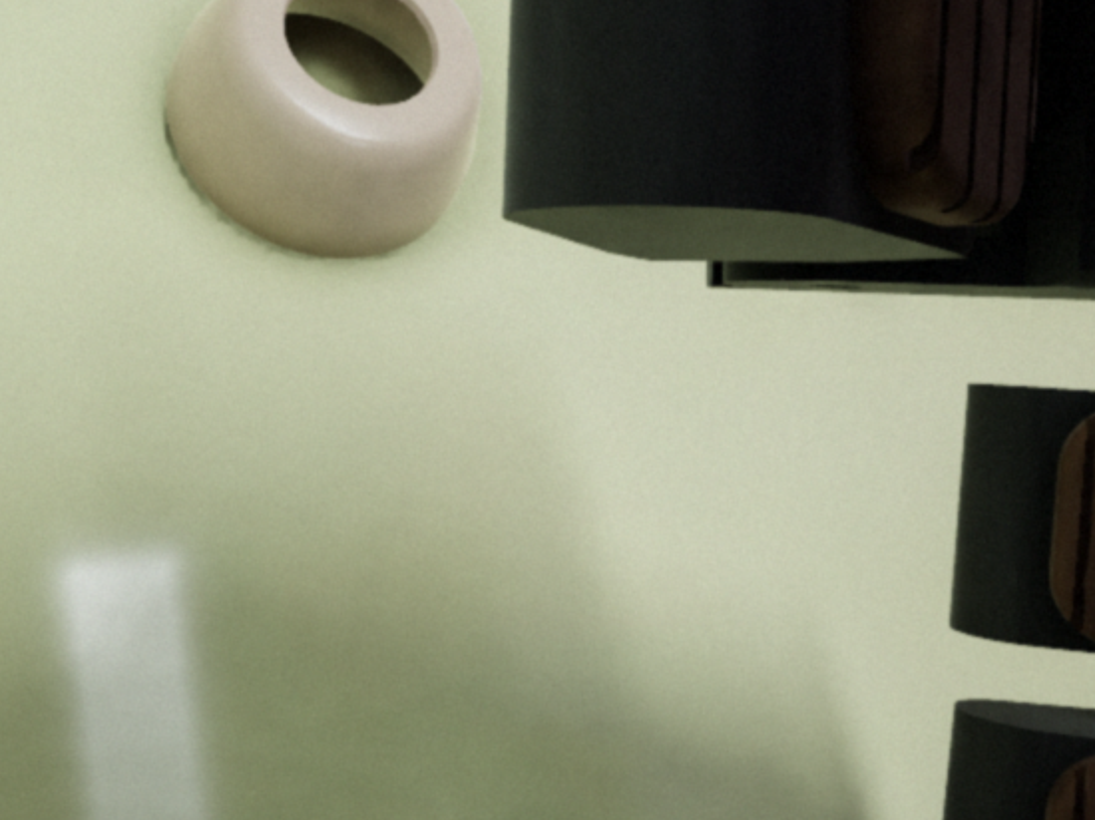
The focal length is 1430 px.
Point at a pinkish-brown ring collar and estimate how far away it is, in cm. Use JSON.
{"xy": [333, 194], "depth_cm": 16.0}
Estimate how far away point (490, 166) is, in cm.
18.3
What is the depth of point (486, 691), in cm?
15.4
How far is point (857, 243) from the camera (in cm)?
5.4
